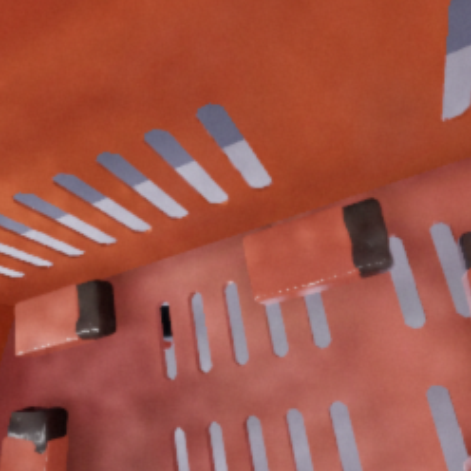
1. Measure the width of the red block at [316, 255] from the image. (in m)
The red block at [316, 255] has a width of 0.023 m.
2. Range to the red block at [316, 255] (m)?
The depth of the red block at [316, 255] is 0.112 m.
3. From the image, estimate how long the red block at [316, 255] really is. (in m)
Judging from the image, the red block at [316, 255] is about 0.042 m long.
